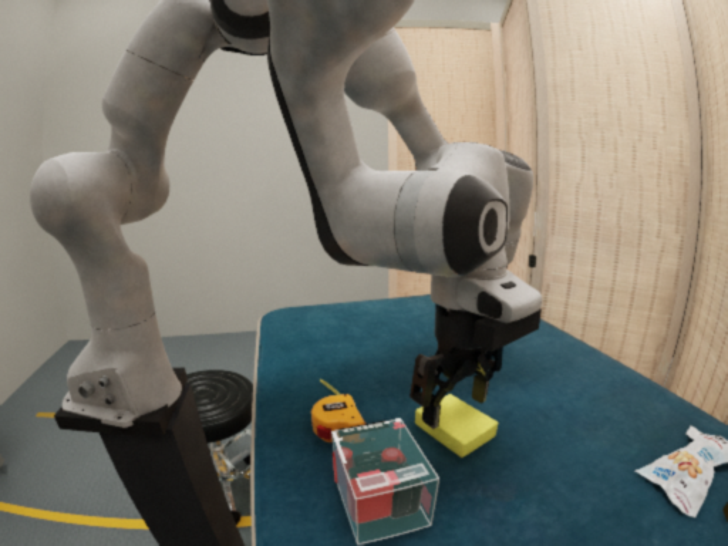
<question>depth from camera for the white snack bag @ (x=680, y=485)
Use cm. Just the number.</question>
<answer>25.6</answer>
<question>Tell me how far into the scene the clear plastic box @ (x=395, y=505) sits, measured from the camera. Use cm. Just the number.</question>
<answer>28.2</answer>
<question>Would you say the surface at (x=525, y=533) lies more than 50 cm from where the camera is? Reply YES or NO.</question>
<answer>NO</answer>
